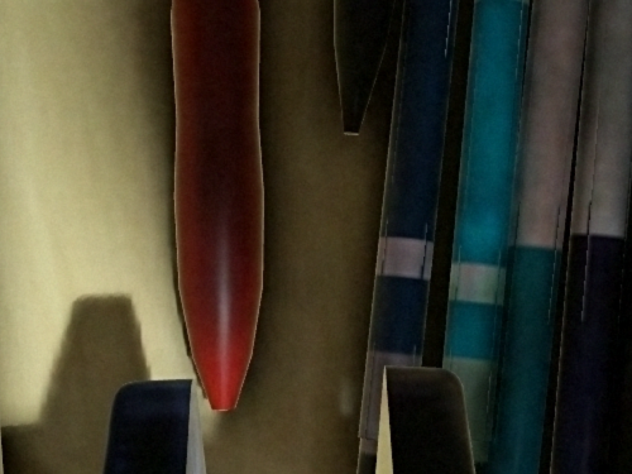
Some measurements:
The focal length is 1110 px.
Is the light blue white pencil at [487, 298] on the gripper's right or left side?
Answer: It's right for the light blue white pencil at [487, 298].
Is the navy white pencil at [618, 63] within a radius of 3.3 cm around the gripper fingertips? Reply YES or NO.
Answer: NO
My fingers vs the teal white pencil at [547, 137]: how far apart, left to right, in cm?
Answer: Probably 3.2 cm right.
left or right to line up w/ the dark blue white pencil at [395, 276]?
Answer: The answer is right.
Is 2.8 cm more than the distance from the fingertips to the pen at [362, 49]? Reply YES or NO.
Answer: NO
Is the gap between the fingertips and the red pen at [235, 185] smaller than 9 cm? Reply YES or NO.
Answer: YES
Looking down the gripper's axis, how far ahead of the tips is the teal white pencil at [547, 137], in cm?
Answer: Looks like 5.0 cm.
